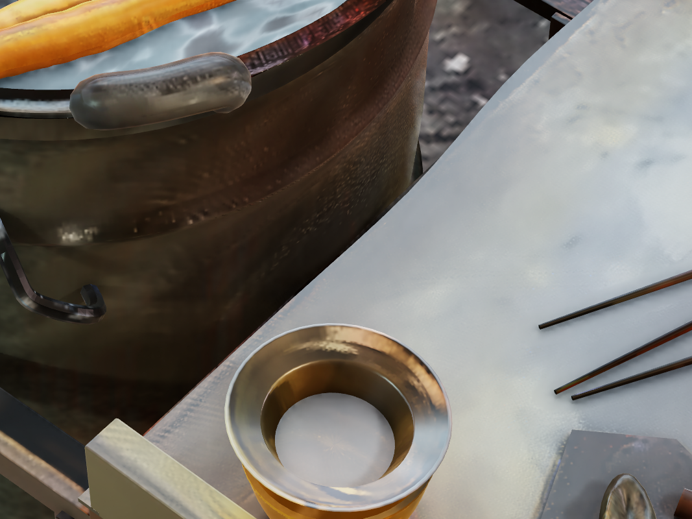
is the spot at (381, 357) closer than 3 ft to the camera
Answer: No.
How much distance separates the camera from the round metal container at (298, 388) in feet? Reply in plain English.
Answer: 6.5 ft or so.
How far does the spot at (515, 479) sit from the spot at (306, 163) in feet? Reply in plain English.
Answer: That's roughly 1.2 ft.
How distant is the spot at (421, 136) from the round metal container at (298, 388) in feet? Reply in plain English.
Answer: Roughly 4.2 ft in a straight line.
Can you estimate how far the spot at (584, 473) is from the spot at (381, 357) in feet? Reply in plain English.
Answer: Roughly 0.5 ft in a straight line.
